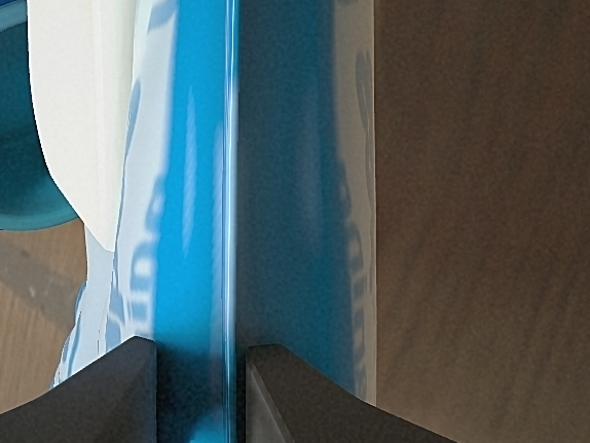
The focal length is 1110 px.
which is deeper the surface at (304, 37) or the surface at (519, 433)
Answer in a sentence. The more distant is the surface at (519, 433).
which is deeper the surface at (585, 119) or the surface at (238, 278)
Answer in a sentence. The more distant is the surface at (585, 119).
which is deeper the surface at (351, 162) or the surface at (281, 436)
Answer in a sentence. The more distant is the surface at (351, 162).
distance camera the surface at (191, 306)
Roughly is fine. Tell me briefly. About 4 in.
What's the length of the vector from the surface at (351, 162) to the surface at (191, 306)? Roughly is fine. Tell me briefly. Just about 1 in.
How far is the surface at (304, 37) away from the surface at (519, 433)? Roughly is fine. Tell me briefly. About 7 in.
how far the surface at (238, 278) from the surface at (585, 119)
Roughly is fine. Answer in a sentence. It's about 7 in.
